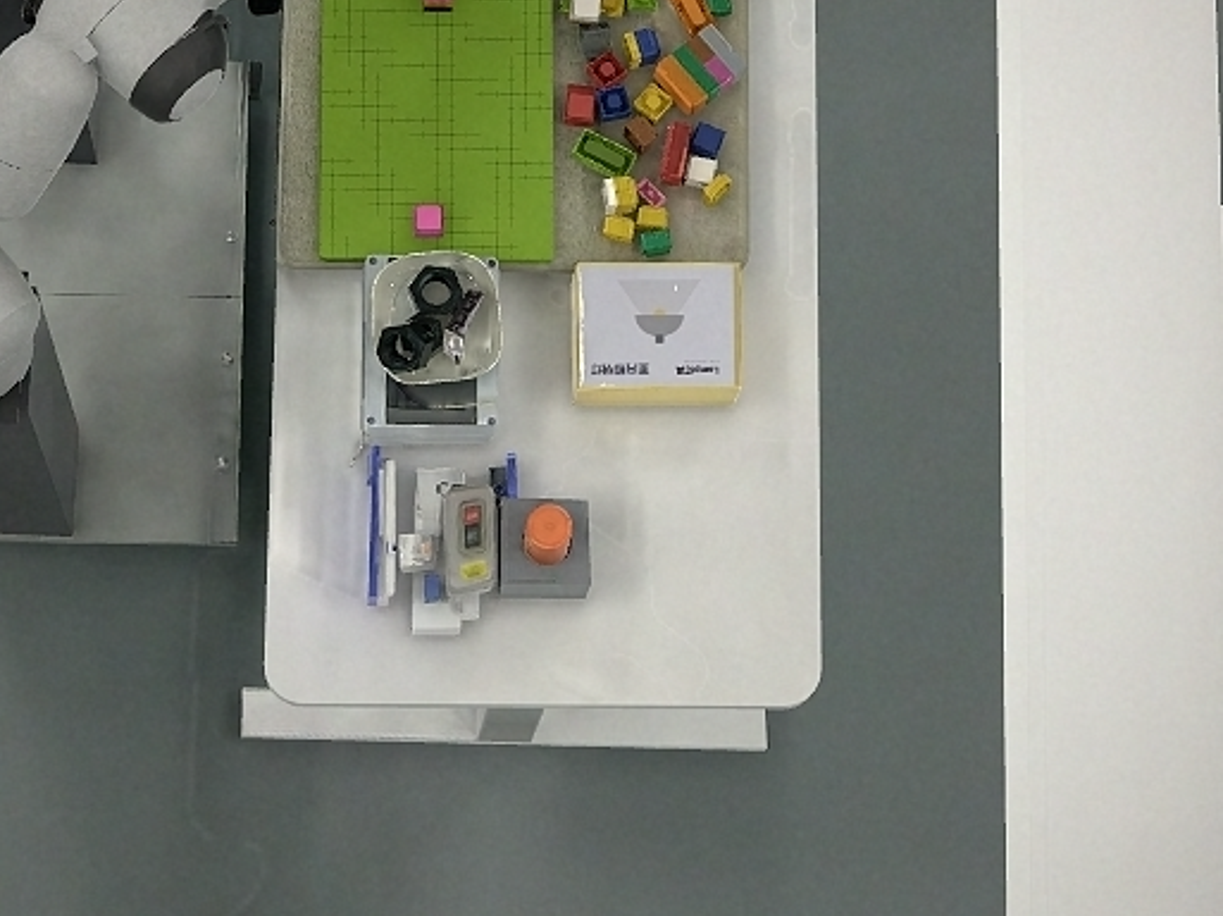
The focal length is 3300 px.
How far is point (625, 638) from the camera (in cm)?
354.0
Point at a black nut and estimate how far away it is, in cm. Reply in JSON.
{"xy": [389, 359], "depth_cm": 347.8}
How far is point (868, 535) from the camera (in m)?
4.319
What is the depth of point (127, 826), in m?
4.182
